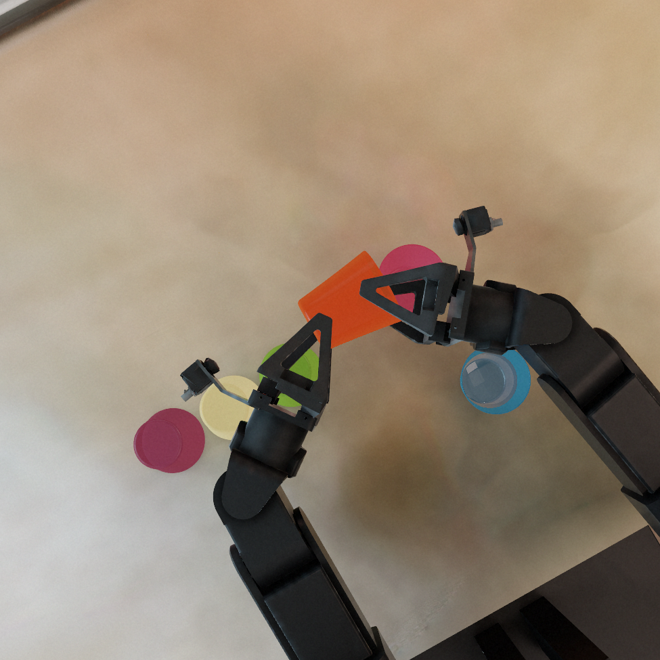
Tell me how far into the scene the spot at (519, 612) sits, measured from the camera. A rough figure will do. ~145 cm.
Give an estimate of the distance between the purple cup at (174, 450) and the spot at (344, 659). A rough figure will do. ~30 cm.
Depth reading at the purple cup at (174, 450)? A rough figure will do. ~91 cm.
